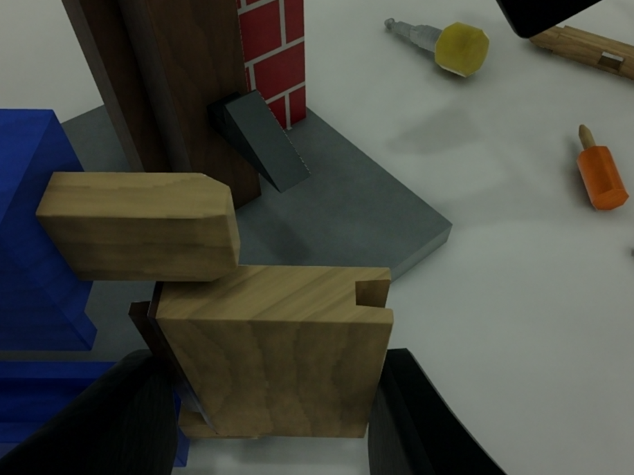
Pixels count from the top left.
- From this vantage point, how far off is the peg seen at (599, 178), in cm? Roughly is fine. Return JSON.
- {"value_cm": 16}
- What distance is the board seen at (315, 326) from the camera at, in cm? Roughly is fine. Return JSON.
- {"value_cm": 6}
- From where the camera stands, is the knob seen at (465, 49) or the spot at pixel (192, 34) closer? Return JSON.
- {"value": "spot at pixel (192, 34)"}
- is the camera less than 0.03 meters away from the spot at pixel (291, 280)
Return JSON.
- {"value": false}
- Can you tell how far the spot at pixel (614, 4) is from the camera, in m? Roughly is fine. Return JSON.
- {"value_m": 0.24}
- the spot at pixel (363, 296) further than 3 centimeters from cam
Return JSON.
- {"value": true}
